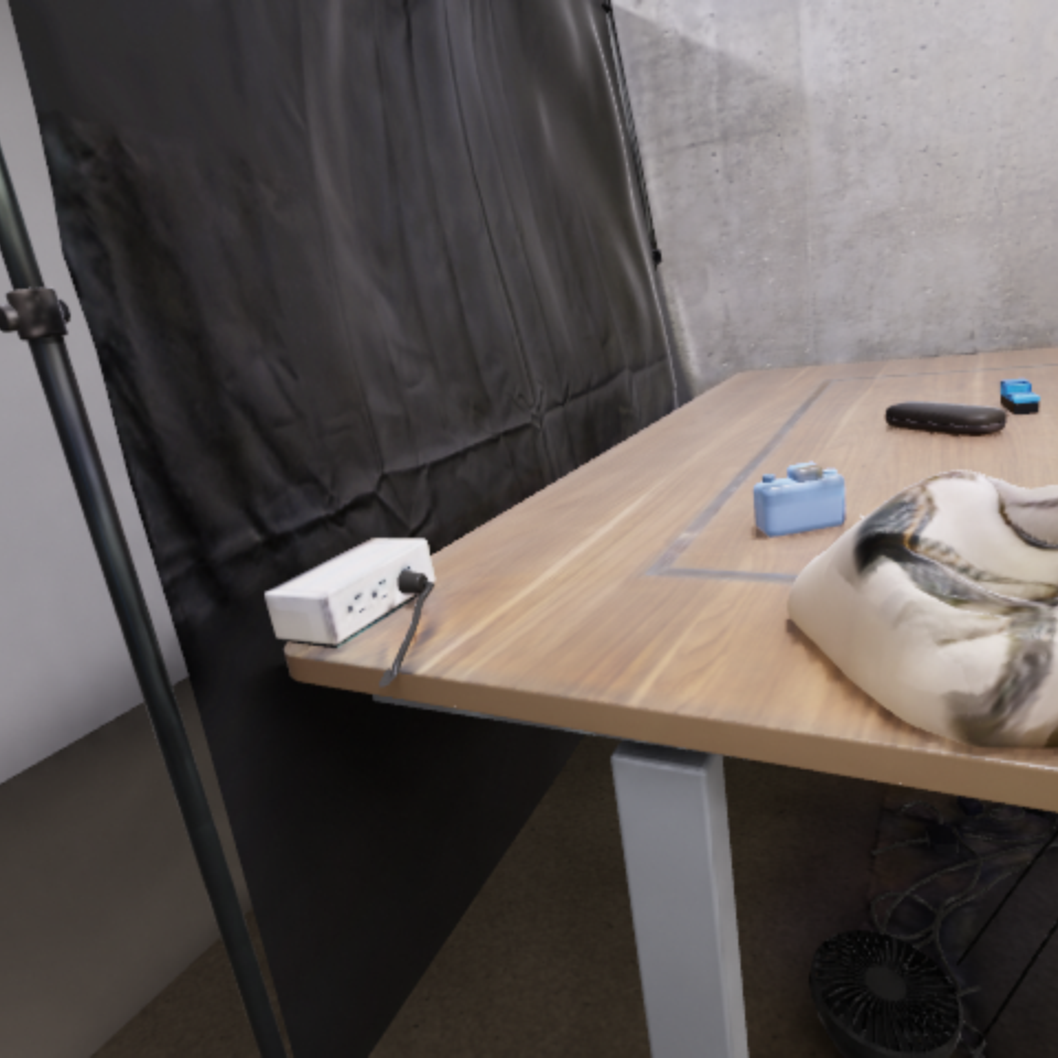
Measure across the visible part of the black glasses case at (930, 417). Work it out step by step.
Real size: about 15.0 cm
Edge pixels: (886, 414), (1004, 423)
Size in the image = sqrt((1004 - 886)^2 + (423 - 414)^2) = 118 px
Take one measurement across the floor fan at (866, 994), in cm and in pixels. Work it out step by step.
Real size: about 21.6 cm
Edge pixels: (811, 994), (956, 994)
Size in the image = 956 - 811 = 145 px
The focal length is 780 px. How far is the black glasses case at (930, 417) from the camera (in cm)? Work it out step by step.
Depth = focal length * real size / size in the image = 780 * 15.0 / 118 = 99.2 cm
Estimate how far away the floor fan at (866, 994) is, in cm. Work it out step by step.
Depth = focal length * real size / size in the image = 780 * 21.6 / 145 = 116.2 cm
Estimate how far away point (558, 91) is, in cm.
145.1
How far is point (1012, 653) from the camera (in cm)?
38.1
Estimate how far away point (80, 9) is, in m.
0.557
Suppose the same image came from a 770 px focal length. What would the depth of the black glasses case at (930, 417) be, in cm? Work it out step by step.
Depth = focal length * real size / size in the image = 770 * 15.0 / 118 = 97.9 cm
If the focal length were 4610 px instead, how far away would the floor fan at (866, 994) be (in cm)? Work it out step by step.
Depth = focal length * real size / size in the image = 4610 * 21.6 / 145 = 686.7 cm
